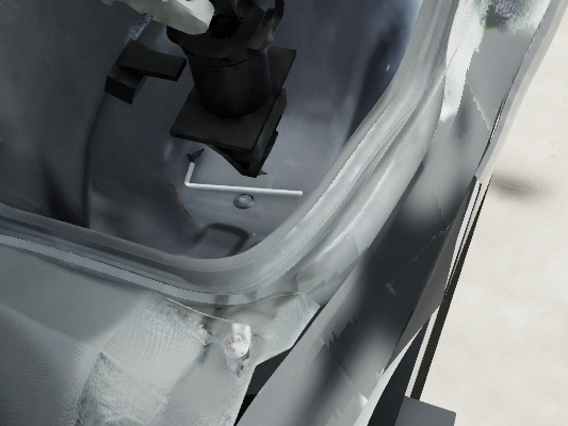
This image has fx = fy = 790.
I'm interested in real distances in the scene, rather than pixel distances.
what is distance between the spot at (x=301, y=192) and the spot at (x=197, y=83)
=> Measured point to point, the spot at (x=301, y=192) and the spot at (x=197, y=83) are 0.175 metres apart.
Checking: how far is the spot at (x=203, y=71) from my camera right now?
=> The spot at (x=203, y=71) sits 0.548 metres from the camera.
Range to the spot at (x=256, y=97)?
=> The estimated depth of the spot at (x=256, y=97) from the camera is 0.574 metres.
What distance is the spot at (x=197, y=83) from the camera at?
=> Along the camera's viewing axis, the spot at (x=197, y=83) is 0.567 metres out.
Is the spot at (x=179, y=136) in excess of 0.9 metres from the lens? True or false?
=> false
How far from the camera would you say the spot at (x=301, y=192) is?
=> The spot at (x=301, y=192) sits 0.705 metres from the camera.
